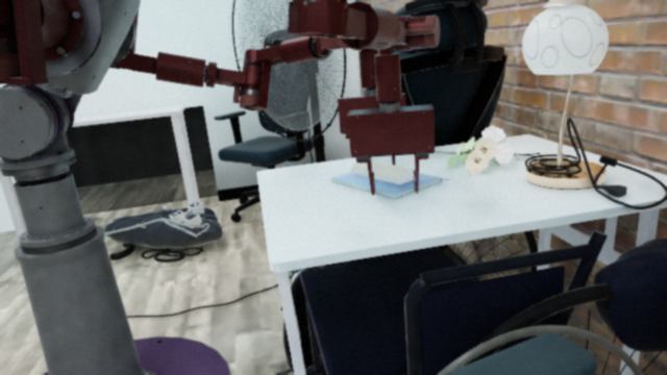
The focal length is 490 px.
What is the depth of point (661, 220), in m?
1.047
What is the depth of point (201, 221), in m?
2.633
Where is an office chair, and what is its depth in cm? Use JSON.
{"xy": [264, 153], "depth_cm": 287.3}
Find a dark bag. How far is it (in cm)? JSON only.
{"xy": [161, 234], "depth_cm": 265.2}
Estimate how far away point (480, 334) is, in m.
0.857
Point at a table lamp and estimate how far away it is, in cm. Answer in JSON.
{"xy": [585, 46], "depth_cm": 82.4}
